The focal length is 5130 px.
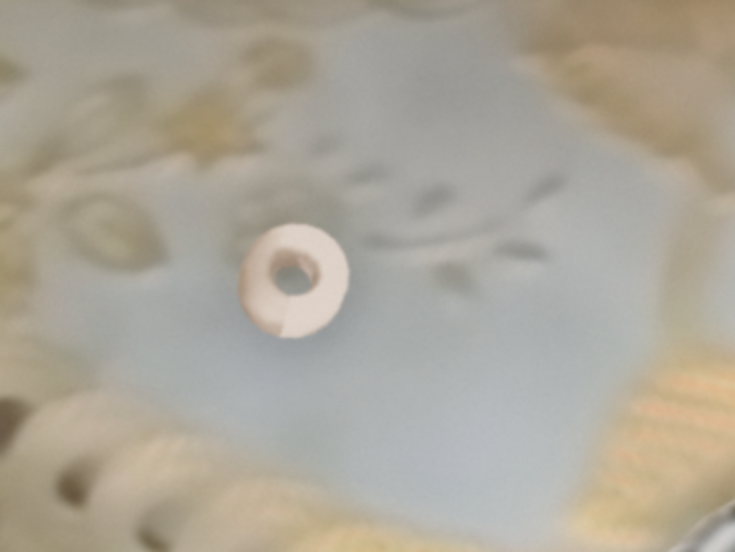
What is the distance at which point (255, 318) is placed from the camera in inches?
23.51

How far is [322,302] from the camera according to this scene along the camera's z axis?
0.596 meters

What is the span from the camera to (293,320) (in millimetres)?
595

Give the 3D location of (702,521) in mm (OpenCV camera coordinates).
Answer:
(38, 28, 585)

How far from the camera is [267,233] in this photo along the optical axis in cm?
60.0

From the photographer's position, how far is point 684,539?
0.584m

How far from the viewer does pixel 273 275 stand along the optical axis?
1.961 feet

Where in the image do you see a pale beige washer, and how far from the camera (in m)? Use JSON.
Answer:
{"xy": [253, 290], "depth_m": 0.596}

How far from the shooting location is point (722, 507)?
586 millimetres

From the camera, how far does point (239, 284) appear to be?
598 millimetres
